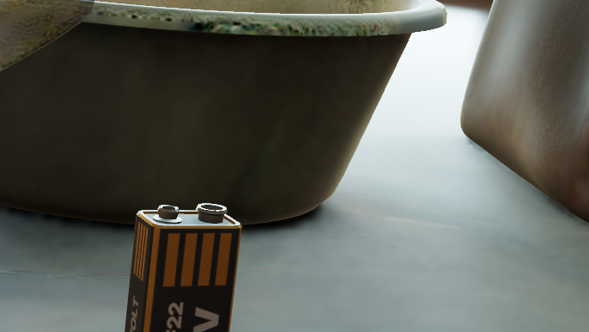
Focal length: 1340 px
**Question:** How far apart, point to point, are the surface at (531, 243) and the surface at (127, 69)? Say it as you would aloud.
**Answer:** two hundred two millimetres

**Question:** Please verify whether the lens is less than 300 millimetres from the surface at (127, 69).
**Answer:** no

**Question:** The surface at (587, 319) vs the surface at (455, 218): is the first one nearer the camera?
**Answer:** yes

**Question:** Checking: how far is the surface at (587, 319) from the surface at (455, 218)? Say it as you would aloud.
**Answer:** one hundred forty-three millimetres

**Question:** what is distance of the surface at (410, 64) to the camera
Say it as you would aloud.
**Answer:** one thousand two hundred thirty-one millimetres

**Question:** What distance is the surface at (337, 213) from the camera at? Say it as you would aloud.
**Answer:** five hundred ninety-three millimetres

**Question:** The surface at (209, 322) or the surface at (531, 243): which one is farther away from the camera?
**Answer:** the surface at (531, 243)

